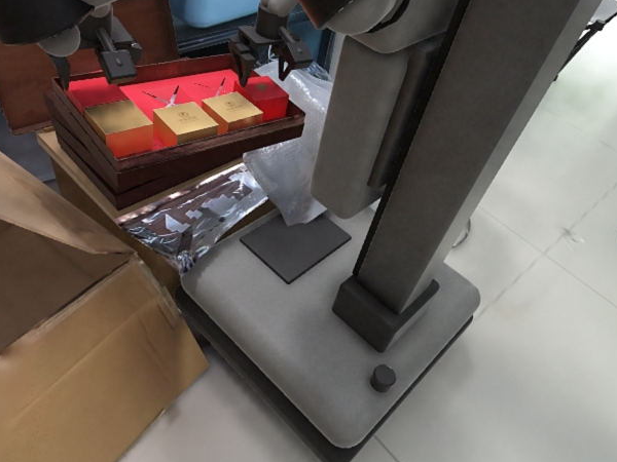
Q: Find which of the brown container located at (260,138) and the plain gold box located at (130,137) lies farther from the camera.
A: The brown container
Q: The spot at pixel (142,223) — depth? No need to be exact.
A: About 90 cm
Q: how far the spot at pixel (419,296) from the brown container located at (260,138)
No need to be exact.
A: About 42 cm
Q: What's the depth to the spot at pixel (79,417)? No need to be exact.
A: About 78 cm
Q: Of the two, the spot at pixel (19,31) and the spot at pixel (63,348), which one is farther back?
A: The spot at pixel (63,348)
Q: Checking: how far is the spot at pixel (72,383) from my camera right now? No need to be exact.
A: About 77 cm
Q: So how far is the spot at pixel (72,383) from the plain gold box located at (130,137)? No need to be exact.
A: About 42 cm
